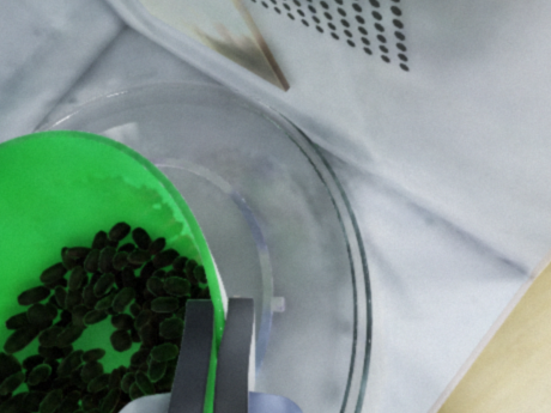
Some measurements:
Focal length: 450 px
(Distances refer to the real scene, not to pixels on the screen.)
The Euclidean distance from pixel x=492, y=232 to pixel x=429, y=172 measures 3.5 cm.
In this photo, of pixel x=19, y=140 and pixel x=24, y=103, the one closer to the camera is pixel x=19, y=140.
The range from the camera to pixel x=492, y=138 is 11.1 cm.
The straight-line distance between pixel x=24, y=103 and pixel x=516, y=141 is 31.1 cm.
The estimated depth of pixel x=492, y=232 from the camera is 17.3 cm.
